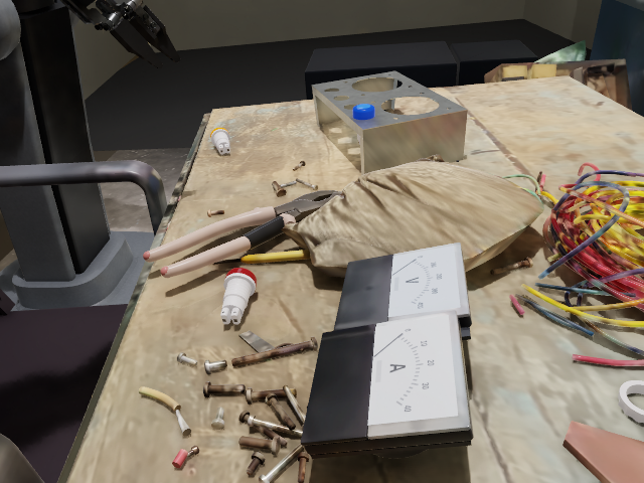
Compute the depth of the ammeter at (398, 413) in camera coordinates. I need it in cm. 26.5
From the camera, how far is the voltmeter at (437, 283)? I need it in cm. 35.1
How far from the camera would you say the surface at (260, 357) is? I need it in cm. 37.0
I'd like the distance from the camera to the white plastic lamp nut at (631, 385). I need it in cm. 32.3
Next, the distance between the voltmeter at (437, 283) and the white plastic lamp nut at (631, 385). I need it in cm. 13.4
What is the distance between the camera and the surface at (294, 196)? I need it in cm. 58.8
Can you tell how far the surface at (151, 459) is from the camera? I need it in cm. 31.0
What's the z-distance of the surface at (286, 199) from the camera? I need it in cm. 58.3
